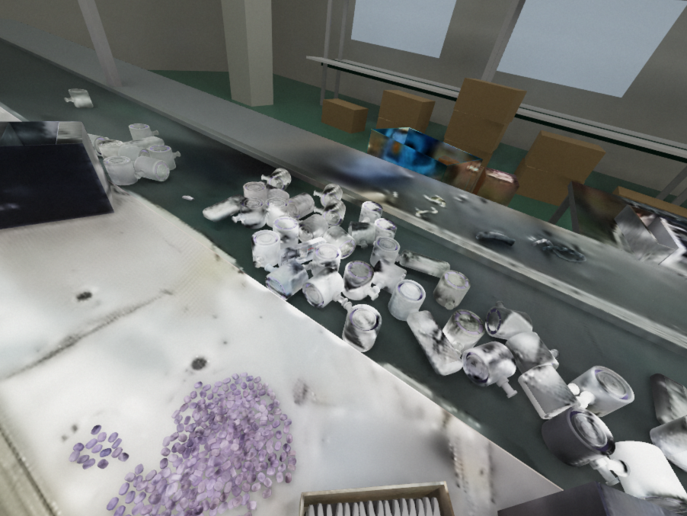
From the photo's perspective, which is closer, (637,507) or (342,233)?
(637,507)

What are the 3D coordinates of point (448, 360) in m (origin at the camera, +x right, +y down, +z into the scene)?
(0.150, 0.146, 0.373)

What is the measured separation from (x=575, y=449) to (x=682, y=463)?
174 millimetres

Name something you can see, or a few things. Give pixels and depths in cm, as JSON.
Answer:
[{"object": "white cylinder", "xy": [384, 248], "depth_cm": 53.7}, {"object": "dark grey box", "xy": [57, 153], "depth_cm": 45.6}]

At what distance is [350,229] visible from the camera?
0.600 m

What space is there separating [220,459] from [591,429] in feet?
1.406

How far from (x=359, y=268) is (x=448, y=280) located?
0.167 metres

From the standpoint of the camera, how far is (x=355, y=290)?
474mm

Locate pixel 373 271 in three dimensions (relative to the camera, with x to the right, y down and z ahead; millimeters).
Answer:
(56, 25, 478)

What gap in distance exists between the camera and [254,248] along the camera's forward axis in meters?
0.501

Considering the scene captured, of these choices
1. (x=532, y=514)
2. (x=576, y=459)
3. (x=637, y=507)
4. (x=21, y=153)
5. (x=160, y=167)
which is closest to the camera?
(x=637, y=507)

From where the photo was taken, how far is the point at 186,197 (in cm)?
66.0

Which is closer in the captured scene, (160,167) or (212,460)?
(212,460)

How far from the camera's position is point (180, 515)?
9.33 inches

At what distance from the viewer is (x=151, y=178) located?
696 mm

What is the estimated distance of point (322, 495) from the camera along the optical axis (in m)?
0.224

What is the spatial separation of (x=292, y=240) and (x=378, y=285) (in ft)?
0.673

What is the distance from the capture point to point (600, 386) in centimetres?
36.2
